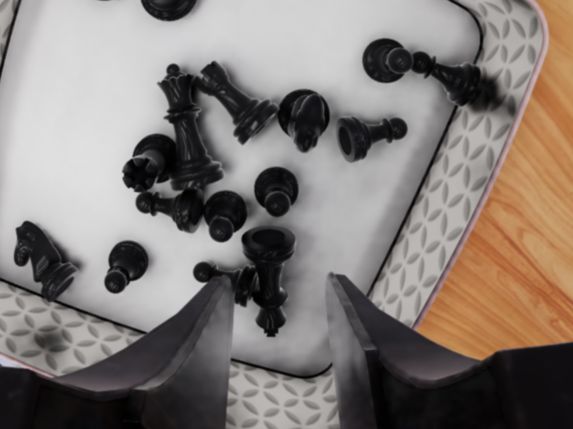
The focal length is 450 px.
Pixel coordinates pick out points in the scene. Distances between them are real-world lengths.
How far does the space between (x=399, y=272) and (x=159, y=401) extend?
11.7 centimetres

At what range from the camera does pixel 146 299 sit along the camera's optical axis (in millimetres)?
178

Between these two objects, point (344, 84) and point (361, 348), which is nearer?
point (361, 348)

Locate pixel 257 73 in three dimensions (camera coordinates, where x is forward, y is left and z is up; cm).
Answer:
(15.1, 1.0, 4.9)

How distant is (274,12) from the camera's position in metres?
0.14

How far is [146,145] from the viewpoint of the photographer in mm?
151

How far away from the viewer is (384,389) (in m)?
0.08

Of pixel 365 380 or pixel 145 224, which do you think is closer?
pixel 365 380

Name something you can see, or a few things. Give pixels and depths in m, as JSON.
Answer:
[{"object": "black queen", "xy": [184, 175], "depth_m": 0.143}, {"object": "black pawn", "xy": [186, 218], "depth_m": 0.150}]

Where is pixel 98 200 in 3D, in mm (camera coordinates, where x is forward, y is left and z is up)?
(163, 73, 6)

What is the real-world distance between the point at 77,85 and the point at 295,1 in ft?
0.28

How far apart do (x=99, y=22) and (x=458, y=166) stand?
5.35 inches

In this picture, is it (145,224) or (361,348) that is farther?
(145,224)

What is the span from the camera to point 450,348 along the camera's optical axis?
0.20 metres

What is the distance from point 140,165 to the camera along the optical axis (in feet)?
0.43

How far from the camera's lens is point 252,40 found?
14.7 centimetres

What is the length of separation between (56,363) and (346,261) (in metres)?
0.12

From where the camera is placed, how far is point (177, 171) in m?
0.15
